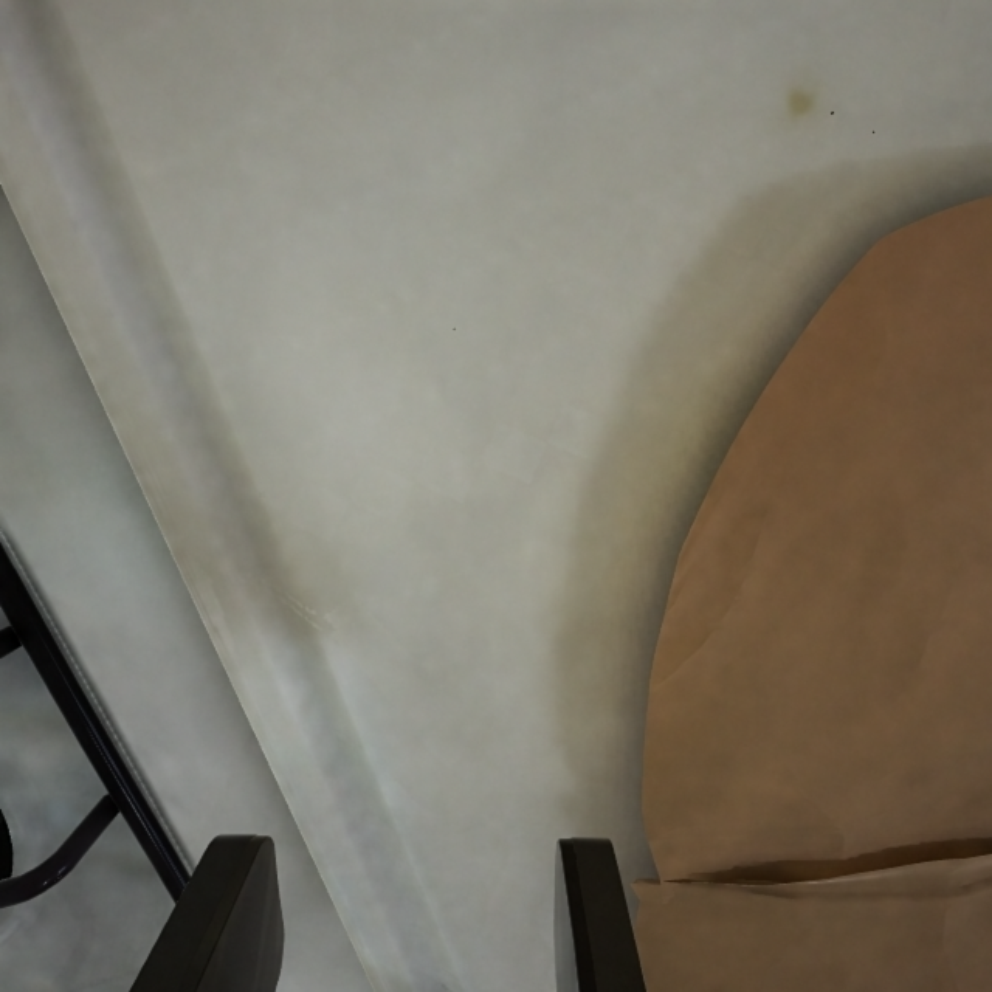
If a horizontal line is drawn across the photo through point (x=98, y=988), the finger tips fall above it.
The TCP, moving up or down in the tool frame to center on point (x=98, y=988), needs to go 7 inches down.
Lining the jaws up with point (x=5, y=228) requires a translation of 4 inches left and 4 inches up.
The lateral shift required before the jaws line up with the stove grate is 4 inches left.
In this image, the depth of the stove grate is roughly 7 inches.
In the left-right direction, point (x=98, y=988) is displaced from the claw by 5 inches left.
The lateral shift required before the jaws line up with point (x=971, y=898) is 4 inches right.
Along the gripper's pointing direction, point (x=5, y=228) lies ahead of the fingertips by 3 inches.
